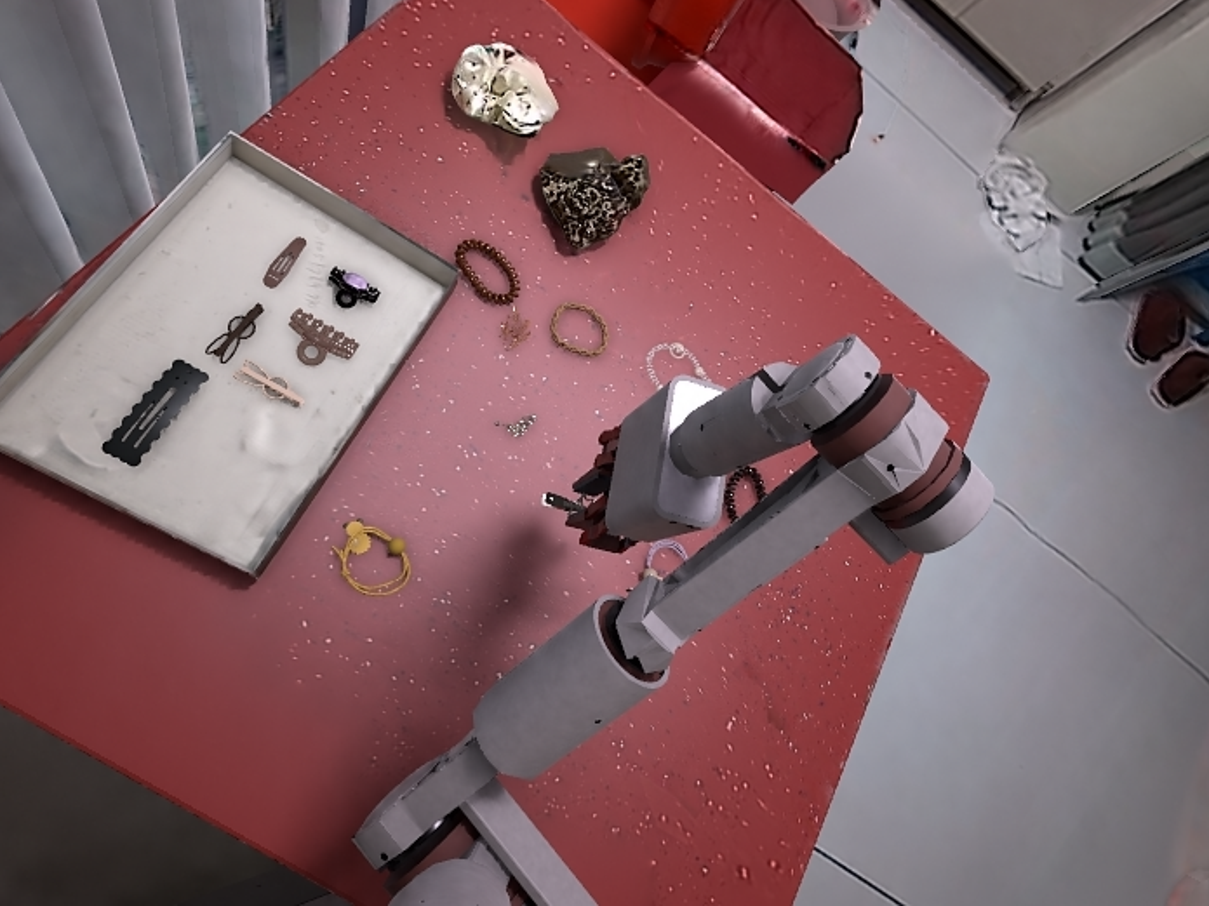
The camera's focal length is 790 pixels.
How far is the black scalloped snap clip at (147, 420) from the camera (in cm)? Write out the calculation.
Physical span ≈ 8.4 cm
Edge pixels: (118, 457), (193, 365)
Span in pixels = √((193 - 118)² + (457 - 365)²) = 119 px
Depth = focal length × physical span / span in pixels = 790 × 8.4 / 119 = 55.8 cm
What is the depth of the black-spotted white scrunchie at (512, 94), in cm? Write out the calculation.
Physical span ≈ 11.2 cm
Edge pixels: (455, 66), (558, 110)
Span in pixels = √((558 - 455)² + (110 - 66)²) = 112 px
Depth = focal length × physical span / span in pixels = 790 × 11.2 / 112 = 79.0 cm
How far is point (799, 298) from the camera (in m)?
0.881
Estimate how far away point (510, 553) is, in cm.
67.0
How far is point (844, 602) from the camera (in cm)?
79.3
